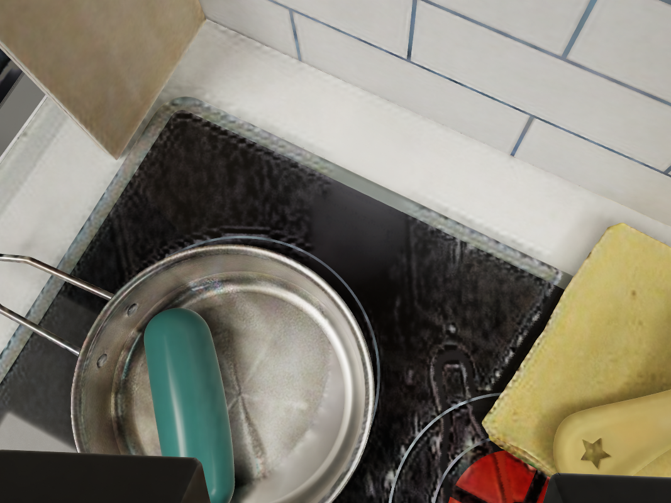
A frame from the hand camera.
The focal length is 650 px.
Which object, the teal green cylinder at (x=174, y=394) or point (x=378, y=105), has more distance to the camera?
Point (x=378, y=105)

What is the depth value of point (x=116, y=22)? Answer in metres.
About 0.228 m

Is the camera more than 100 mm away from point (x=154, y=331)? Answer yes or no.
Yes

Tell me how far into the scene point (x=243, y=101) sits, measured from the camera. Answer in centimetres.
About 27.4 cm

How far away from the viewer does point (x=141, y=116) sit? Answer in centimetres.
About 27.1 cm

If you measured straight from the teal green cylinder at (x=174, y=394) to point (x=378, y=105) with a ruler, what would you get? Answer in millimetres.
About 141 mm

